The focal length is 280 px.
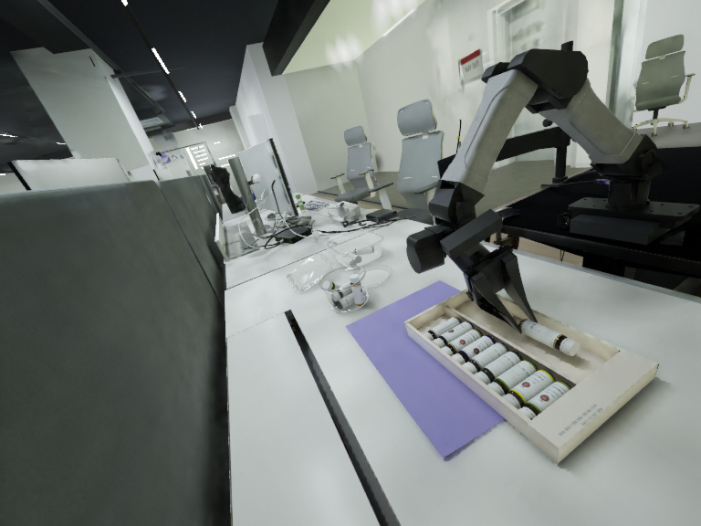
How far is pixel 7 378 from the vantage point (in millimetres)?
190

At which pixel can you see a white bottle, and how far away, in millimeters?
(535, 331), 432 millimeters

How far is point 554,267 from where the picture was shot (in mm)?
626

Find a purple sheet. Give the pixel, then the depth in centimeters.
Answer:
[415,381], 44.6 centimeters

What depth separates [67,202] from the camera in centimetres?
34.4

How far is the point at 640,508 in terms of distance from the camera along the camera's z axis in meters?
0.260

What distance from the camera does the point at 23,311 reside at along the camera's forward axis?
22.2cm

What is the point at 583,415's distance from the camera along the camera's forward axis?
1.033ft

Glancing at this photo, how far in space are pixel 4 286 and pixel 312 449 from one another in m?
0.364

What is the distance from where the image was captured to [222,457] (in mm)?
473

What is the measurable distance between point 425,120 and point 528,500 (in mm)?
2102

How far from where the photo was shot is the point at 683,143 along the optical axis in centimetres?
111.9

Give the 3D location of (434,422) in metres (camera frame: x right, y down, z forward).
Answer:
(0.113, 0.213, 0.379)

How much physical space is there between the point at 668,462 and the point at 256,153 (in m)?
1.597

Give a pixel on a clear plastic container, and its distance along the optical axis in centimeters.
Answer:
(318, 267), 89.5 centimeters

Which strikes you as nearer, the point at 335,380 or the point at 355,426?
the point at 355,426

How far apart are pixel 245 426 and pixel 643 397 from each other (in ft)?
1.778

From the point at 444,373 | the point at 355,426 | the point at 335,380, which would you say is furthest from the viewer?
the point at 335,380

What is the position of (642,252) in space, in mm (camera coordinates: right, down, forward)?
(581, -21, 565)

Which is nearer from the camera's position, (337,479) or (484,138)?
(337,479)
